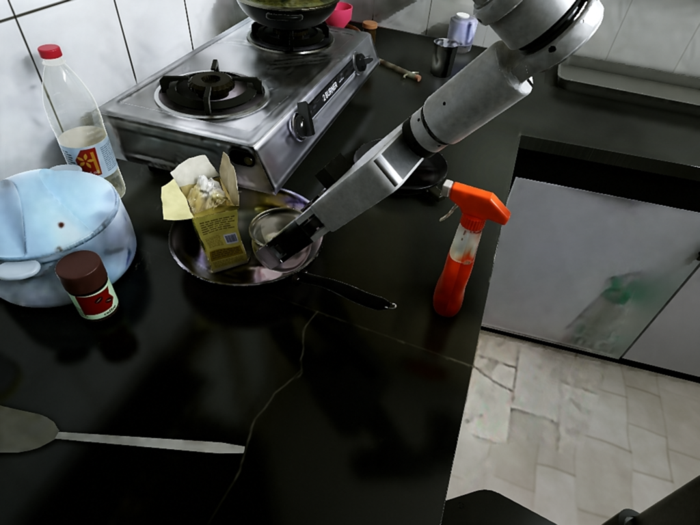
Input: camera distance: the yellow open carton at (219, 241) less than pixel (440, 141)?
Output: no
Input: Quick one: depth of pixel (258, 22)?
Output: 1.067 metres
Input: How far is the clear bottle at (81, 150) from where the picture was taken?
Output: 0.746 metres
